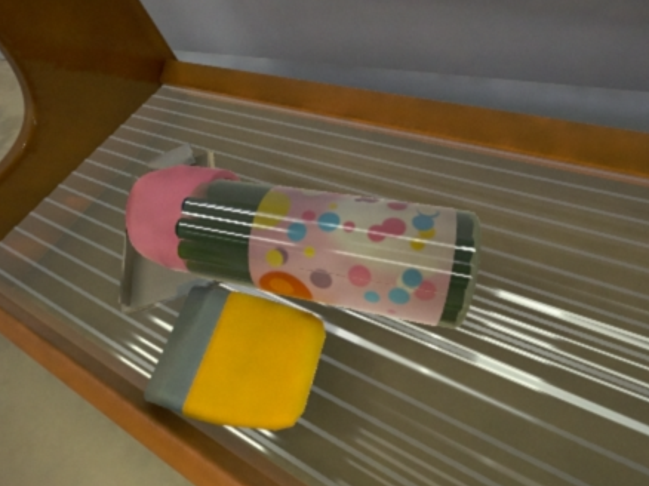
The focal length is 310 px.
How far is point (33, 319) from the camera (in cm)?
13.8
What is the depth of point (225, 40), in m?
0.253
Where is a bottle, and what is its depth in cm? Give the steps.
Position in the image: (307, 227)
Opposite edges: (179, 218), (478, 273)
Size in the image = sqrt((478 - 179)^2 + (273 - 218)^2) = 304 px
True size ≈ 9.2 cm
Distance = focal length * true size / size in the image = 310 * 9.2 / 304 = 9.4 cm
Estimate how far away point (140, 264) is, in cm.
14.4
